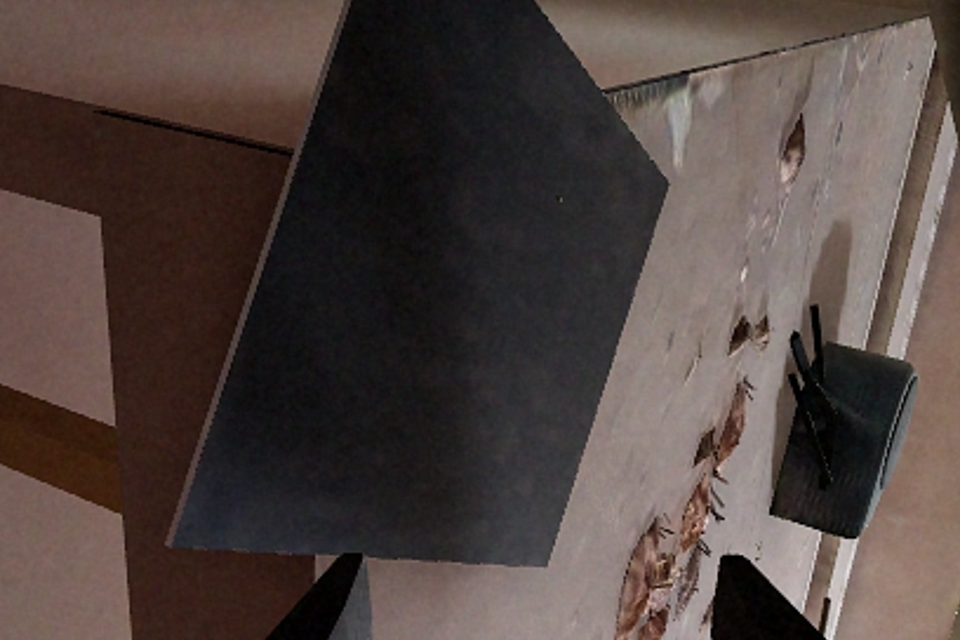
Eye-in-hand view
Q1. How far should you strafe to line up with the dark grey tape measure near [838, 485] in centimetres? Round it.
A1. right: 13cm

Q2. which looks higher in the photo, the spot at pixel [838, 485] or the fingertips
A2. the spot at pixel [838, 485]

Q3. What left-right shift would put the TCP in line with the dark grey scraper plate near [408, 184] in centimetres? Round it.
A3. left: 2cm

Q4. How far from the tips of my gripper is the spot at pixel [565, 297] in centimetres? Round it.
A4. approx. 9cm

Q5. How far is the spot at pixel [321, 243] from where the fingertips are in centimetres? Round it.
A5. approx. 5cm

